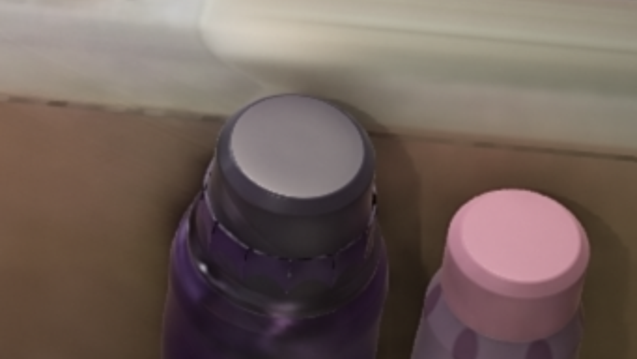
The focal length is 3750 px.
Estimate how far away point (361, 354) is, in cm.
166.8
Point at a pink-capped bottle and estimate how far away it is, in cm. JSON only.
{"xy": [522, 339], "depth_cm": 164.0}
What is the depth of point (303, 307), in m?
1.626
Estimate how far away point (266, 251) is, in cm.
161.2
